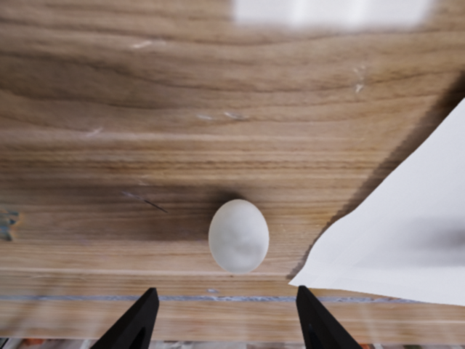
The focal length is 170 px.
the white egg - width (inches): 1.6
